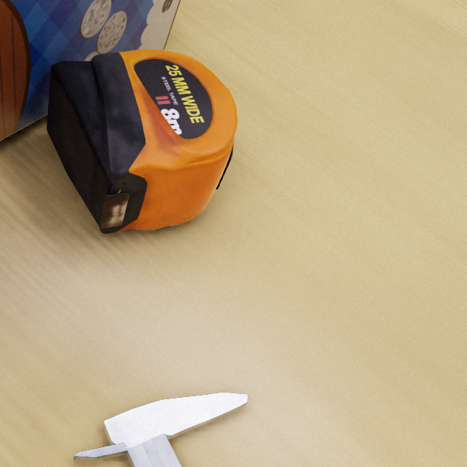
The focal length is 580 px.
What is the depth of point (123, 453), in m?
0.211
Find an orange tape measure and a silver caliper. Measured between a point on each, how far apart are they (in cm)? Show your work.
Orange tape measure: pixel (148, 158), depth ≈ 24.3 cm
Silver caliper: pixel (133, 436), depth ≈ 21.4 cm
Offset across the image ≈ 10.6 cm
Depth offset = 24.3 − 21.4 = 2.9 cm
Distance = √(offset across the image² + depth offset²) = √(10.6² + 2.9²) = 11.0 cm
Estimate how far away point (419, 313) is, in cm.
29.3
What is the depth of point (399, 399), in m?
0.259
